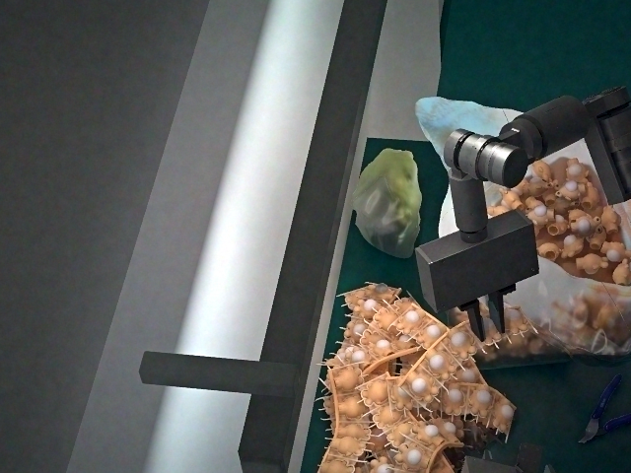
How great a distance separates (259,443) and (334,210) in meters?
0.267

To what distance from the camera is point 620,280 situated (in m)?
2.271

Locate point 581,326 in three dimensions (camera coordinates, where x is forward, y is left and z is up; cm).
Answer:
(222.2, -37.2, -12.6)

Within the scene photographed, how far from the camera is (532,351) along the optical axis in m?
2.309

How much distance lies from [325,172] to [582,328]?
774mm

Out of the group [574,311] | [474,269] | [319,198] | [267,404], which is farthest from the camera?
[574,311]

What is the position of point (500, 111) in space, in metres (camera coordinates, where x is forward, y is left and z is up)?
(2.441, -0.285, 0.192)

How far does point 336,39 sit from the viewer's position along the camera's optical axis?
5.510 feet

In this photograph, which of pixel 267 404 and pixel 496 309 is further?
pixel 496 309

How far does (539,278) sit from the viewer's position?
2.278 meters

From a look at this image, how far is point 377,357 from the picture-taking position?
7.448 feet

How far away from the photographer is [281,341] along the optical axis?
1.442 m

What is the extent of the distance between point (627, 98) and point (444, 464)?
557mm

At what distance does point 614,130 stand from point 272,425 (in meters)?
0.868

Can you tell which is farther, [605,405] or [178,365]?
[605,405]

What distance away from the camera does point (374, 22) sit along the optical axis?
169.1cm

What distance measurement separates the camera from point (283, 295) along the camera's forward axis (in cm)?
147.5
